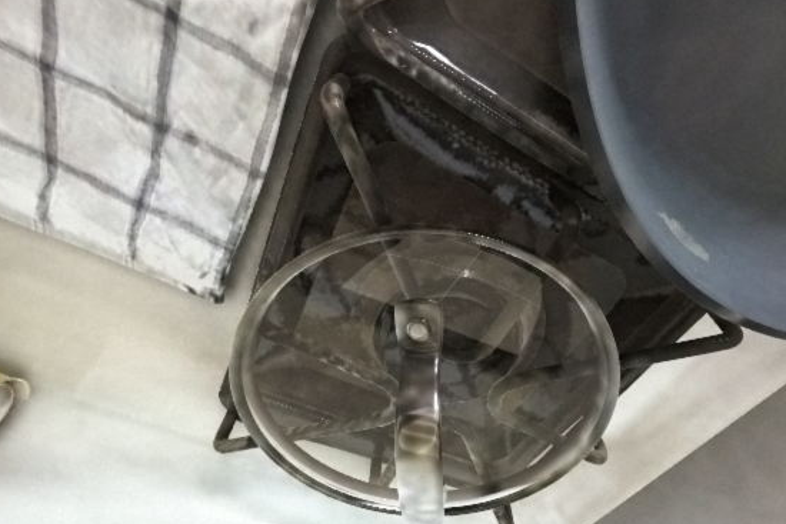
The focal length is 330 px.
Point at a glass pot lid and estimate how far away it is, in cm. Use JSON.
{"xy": [482, 377], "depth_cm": 13.0}
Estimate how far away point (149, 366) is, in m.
0.199
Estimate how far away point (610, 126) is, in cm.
8.8
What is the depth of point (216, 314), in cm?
18.1
